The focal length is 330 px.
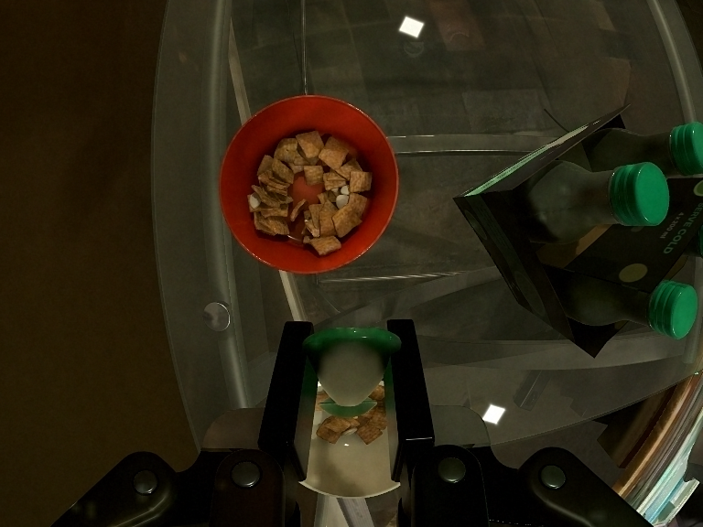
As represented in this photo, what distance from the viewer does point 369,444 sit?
26.0 cm

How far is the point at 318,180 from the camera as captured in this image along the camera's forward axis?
0.245m

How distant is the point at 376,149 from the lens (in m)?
0.220

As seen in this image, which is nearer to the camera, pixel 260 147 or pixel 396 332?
pixel 396 332

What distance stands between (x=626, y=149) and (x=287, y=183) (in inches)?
8.85

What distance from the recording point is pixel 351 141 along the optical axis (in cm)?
24.0

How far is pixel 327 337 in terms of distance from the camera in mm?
64

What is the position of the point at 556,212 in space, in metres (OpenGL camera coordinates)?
(0.101, 0.025, -0.140)

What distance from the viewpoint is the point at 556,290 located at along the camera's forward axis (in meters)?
0.177

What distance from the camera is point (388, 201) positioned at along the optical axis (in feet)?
0.708

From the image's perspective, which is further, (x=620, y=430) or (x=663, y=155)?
(x=620, y=430)

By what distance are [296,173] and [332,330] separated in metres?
0.207

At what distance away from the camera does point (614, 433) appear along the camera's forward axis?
436 mm

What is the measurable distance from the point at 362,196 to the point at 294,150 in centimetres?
6.2

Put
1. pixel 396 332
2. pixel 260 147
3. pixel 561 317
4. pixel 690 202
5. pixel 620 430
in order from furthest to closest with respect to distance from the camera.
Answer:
pixel 620 430 → pixel 260 147 → pixel 561 317 → pixel 690 202 → pixel 396 332

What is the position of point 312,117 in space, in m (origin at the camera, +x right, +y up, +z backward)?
(-0.028, 0.106, -0.224)

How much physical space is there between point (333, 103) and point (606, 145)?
175 mm
